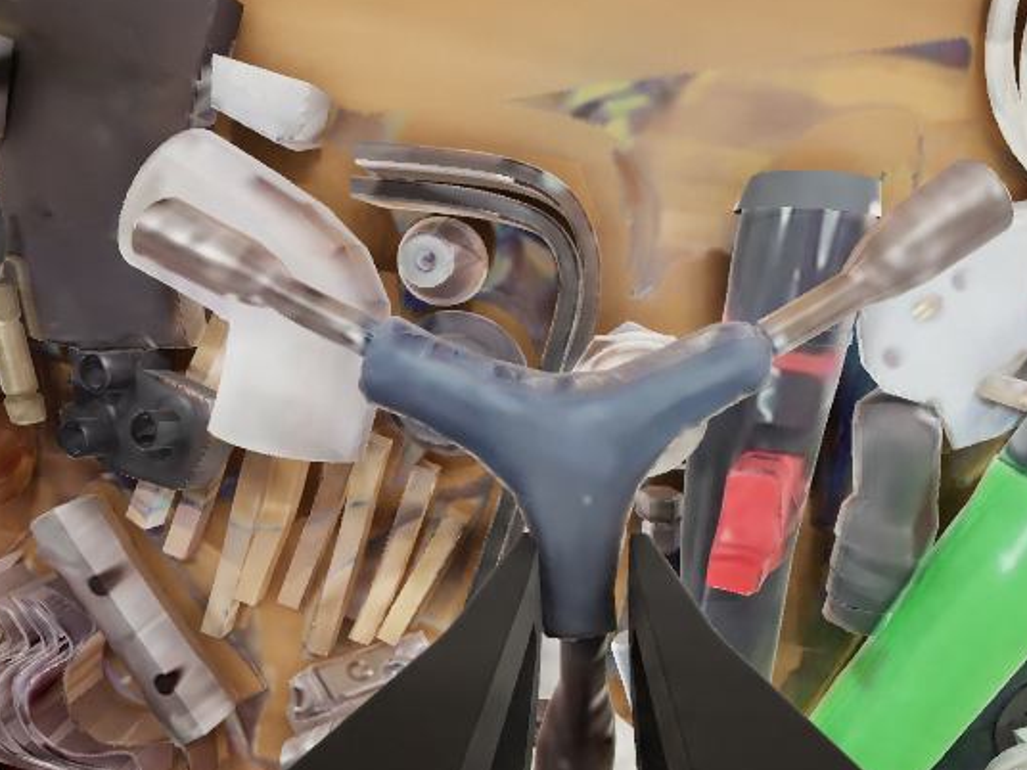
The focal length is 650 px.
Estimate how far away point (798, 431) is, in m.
0.146
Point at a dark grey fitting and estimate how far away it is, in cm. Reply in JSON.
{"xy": [882, 527], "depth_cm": 15.8}
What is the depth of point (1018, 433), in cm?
15.0
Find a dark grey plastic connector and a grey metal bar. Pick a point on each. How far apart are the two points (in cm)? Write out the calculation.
Dark grey plastic connector: at (136, 395), depth ~ 16.5 cm
Grey metal bar: at (119, 615), depth ~ 17.7 cm
Difference in the image plane ~ 6.0 cm
Depth difference = 17.7 - 16.5 = 1.2 cm
Distance = sqrt(difference in the image plane**2 + depth difference**2) = sqrt(6.0**2 + 1.2**2) = 6.1 cm
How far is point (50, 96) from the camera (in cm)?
15.2
